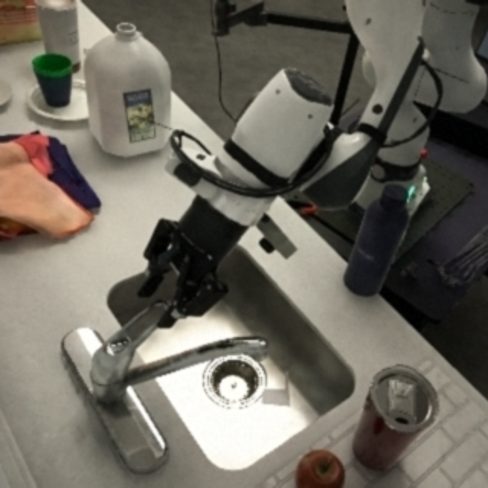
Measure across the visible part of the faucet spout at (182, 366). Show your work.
Actual span ~ 24.0 cm
Edge pixels: (93, 388), (268, 346)
Span in the image = sqrt((268 - 93)**2 + (388 - 346)**2) = 180 px
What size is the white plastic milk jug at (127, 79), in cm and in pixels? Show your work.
Actual span ~ 25.8 cm
Edge pixels: (127, 23), (127, 157)
Span in the image = 157 - 23 = 134 px
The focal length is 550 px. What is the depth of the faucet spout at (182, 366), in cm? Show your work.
Depth = focal length * actual span / span in the image = 550 * 24.0 / 180 = 73.3 cm
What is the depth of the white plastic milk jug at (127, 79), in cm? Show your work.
Depth = focal length * actual span / span in the image = 550 * 25.8 / 134 = 105.9 cm
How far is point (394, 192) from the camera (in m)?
0.871
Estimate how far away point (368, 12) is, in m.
0.702
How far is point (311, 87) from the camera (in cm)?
61.6
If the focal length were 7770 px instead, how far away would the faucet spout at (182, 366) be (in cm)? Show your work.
Depth = focal length * actual span / span in the image = 7770 * 24.0 / 180 = 1036.0 cm
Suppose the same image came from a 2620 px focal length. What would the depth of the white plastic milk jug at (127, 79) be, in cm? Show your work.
Depth = focal length * actual span / span in the image = 2620 * 25.8 / 134 = 504.4 cm
